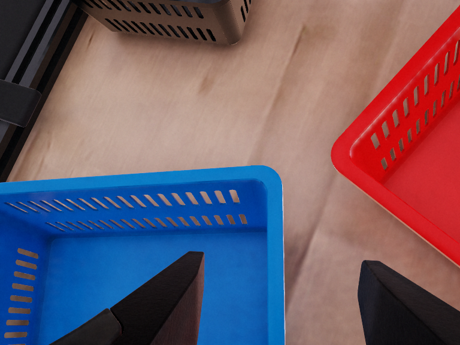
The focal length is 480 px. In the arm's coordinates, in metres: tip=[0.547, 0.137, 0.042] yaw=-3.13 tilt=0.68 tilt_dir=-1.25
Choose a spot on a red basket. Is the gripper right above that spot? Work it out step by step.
Red basket: at (410, 187)
Where the gripper would land: (323, 305)
Offset right in the image ~ 0.042 m
Offset up in the image ~ 0.057 m
Image right, in the arm's axes = (cos(yaw), sin(yaw)) = (cos(-3.13), sin(-3.13)) = (-1.000, -0.012)
Image up, in the arm's axes = (-sin(yaw), cos(yaw)) = (0.012, -1.000)
Move = offset right * image right + offset up * image up = 0.042 * (-1.000, -0.012) + 0.057 * (0.012, -1.000) = (-0.041, -0.058) m
Goal = tip + move = (0.547, 0.137) + (-0.041, -0.058) = (0.506, 0.079) m
Distance to move = sqrt((-0.041)**2 + (-0.058)**2) = 0.071 m
Lined up (within 0.02 m)? 0.071 >= 0.02, so no
